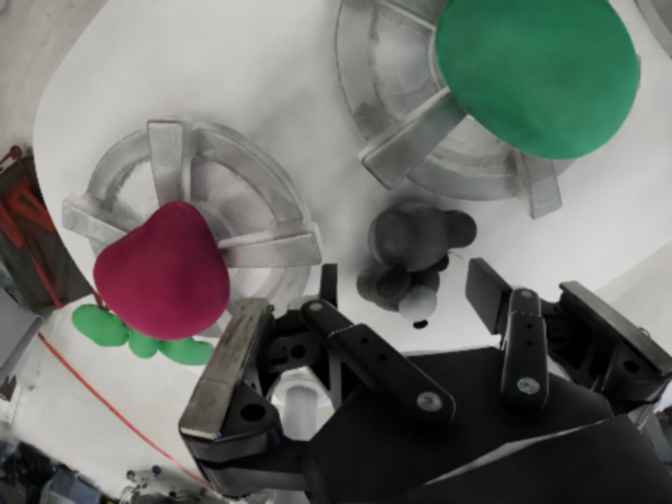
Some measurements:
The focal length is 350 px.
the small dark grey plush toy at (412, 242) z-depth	13.1 centimeters
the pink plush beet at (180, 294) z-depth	12.3 centimeters
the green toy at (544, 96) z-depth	6.8 centimeters
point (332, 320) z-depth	11.0 centimeters
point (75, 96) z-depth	12.8 centimeters
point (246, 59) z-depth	12.7 centimeters
